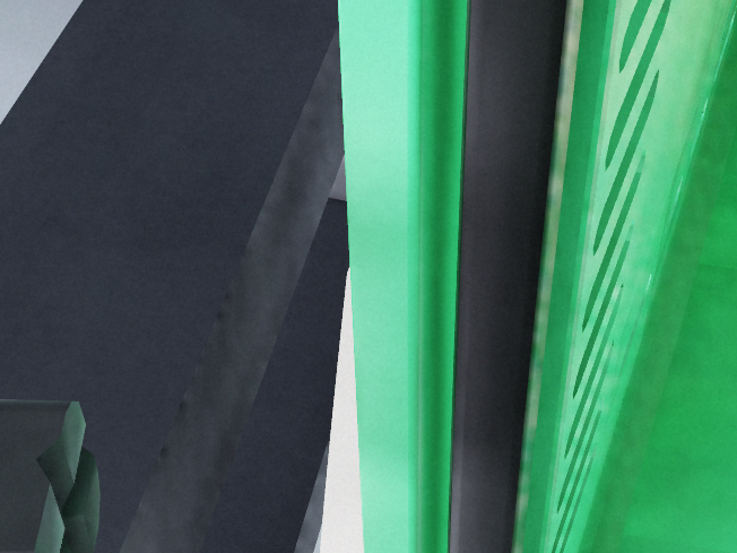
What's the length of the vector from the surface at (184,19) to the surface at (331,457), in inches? 16.3 in
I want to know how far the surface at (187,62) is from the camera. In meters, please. 0.707 m
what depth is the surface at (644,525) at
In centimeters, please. 24.7 cm
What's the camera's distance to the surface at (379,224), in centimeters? 11.2 cm
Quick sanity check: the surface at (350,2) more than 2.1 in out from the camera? yep
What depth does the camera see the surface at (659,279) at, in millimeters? 271 mm
